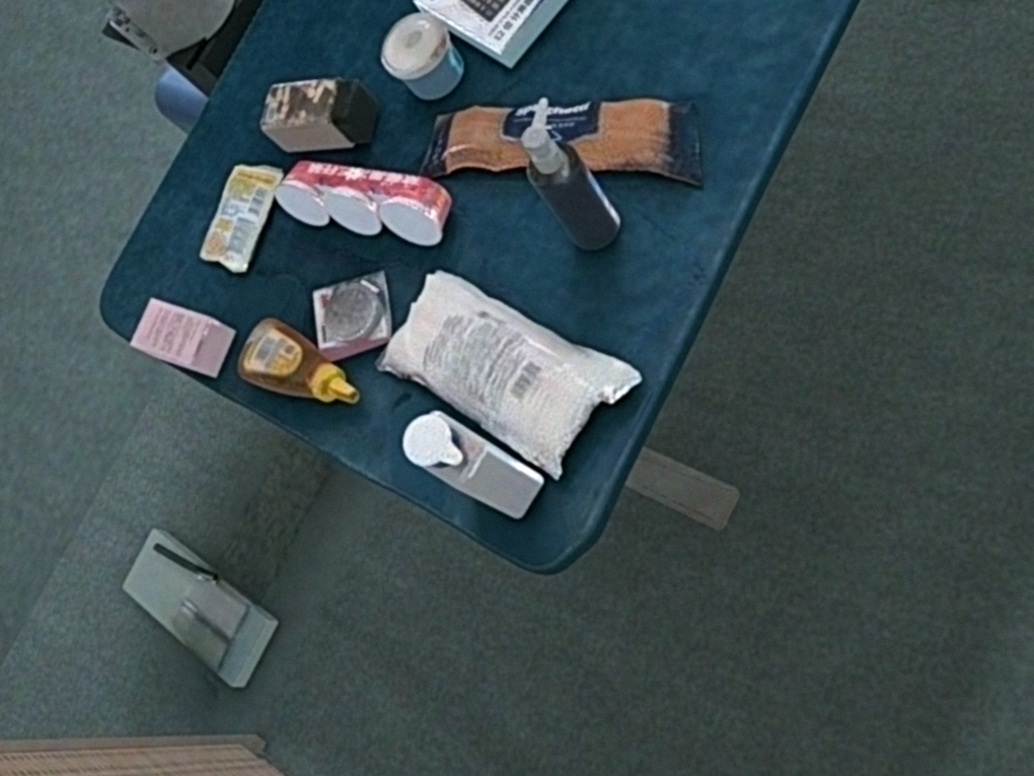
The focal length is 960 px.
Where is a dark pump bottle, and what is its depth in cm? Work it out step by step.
Pixel: (569, 203)
Edges: (552, 211), (595, 182)
Size in pixels = sqrt((595 - 552)^2 + (211 - 182)^2) = 52 px
Real size: about 4.5 cm
Distance = focal length * real size / size in pixels = 960 * 4.5 / 52 = 83.1 cm
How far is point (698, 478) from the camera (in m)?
1.503
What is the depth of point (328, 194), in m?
1.009
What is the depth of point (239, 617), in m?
1.782
